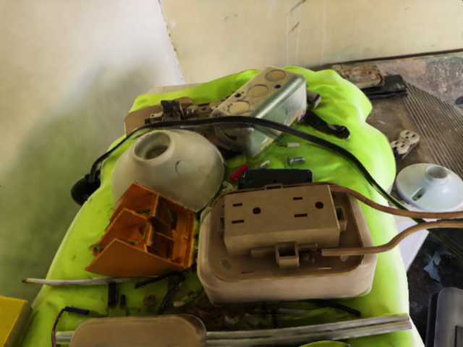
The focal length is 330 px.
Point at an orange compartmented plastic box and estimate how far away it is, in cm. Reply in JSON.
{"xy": [163, 241], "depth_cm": 26.8}
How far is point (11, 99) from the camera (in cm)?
37.1
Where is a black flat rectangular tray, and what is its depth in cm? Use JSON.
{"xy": [396, 84], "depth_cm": 76.5}
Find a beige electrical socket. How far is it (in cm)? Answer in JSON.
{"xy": [260, 246], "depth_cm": 20.0}
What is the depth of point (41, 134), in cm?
41.4
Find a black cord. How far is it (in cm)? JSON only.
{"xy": [80, 187], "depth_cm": 40.6}
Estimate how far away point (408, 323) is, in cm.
20.6
